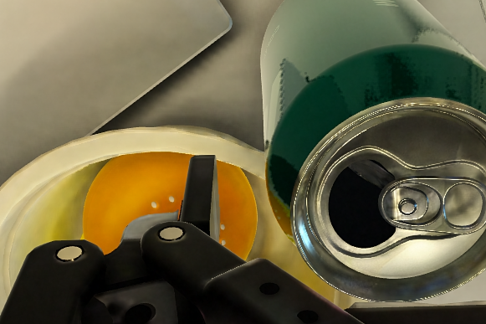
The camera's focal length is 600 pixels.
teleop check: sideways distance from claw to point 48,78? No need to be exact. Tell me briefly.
About 0.10 m left, I think.
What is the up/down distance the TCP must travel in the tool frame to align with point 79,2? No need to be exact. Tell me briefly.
Moving 0.03 m up aligns it.
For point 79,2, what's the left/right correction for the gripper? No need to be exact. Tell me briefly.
Probably 0.09 m left.
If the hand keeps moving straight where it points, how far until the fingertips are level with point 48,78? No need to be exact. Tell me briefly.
0.06 m ahead.
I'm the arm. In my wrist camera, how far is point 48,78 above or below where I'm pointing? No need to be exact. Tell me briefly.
Offset is 0.01 m up.
